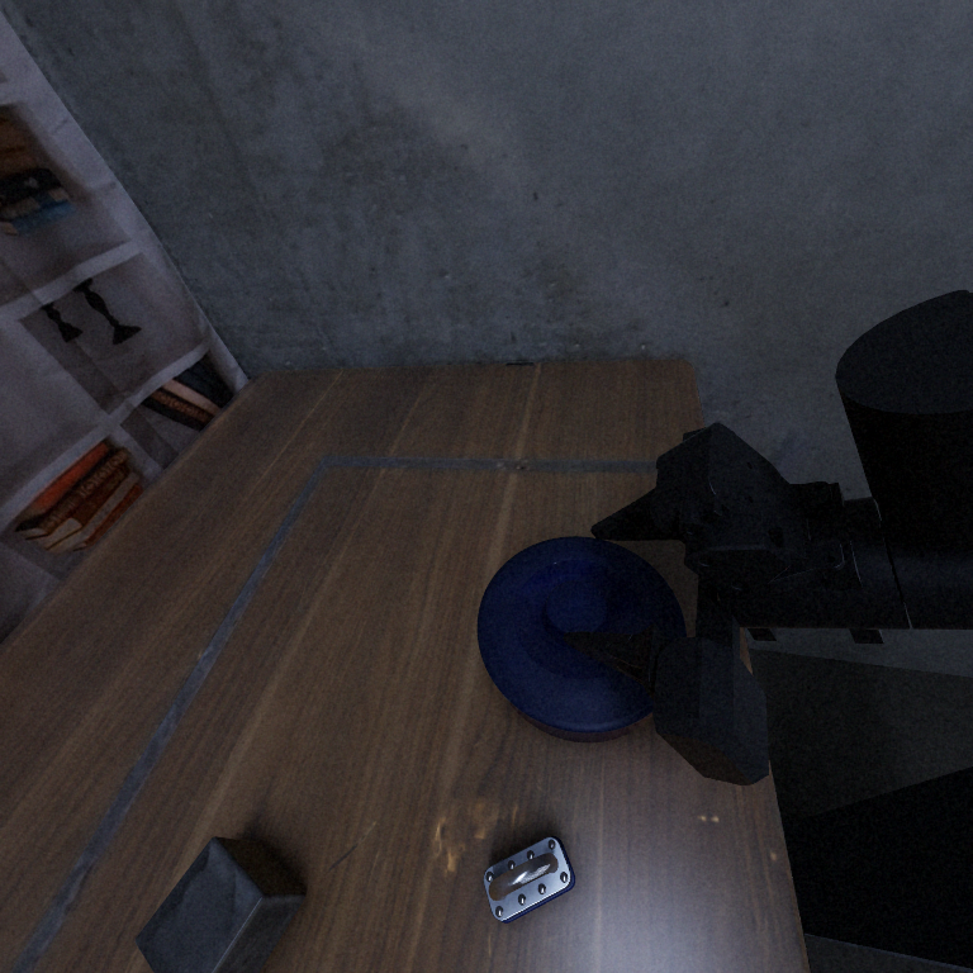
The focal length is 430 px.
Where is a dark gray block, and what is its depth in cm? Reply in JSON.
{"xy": [205, 907], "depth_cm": 24.6}
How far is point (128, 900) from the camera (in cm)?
29.8
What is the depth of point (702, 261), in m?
0.523
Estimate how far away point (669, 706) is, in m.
0.173
